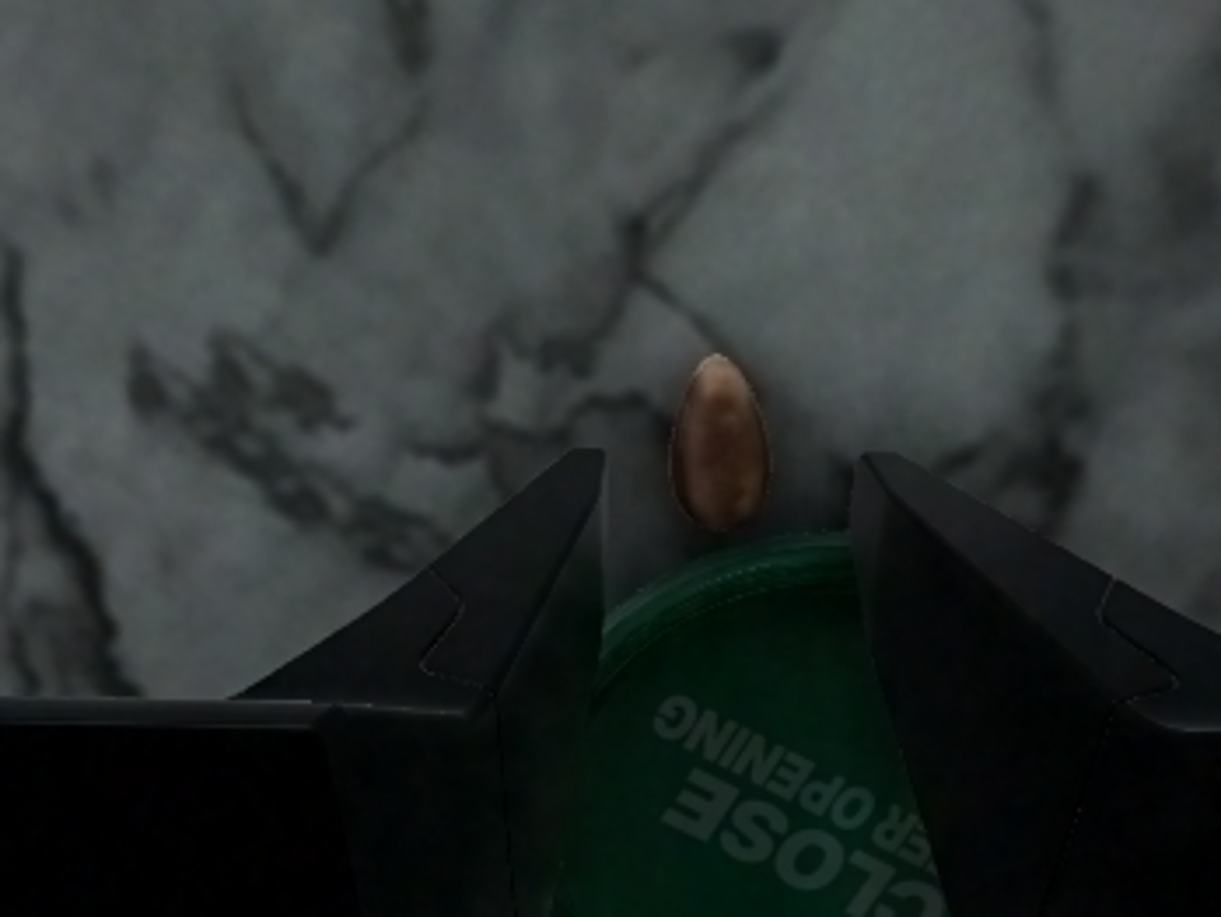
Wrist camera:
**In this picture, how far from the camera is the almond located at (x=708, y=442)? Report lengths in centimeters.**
11.7

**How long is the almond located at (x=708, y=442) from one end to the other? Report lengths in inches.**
0.9

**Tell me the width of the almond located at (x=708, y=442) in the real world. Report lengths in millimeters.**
12

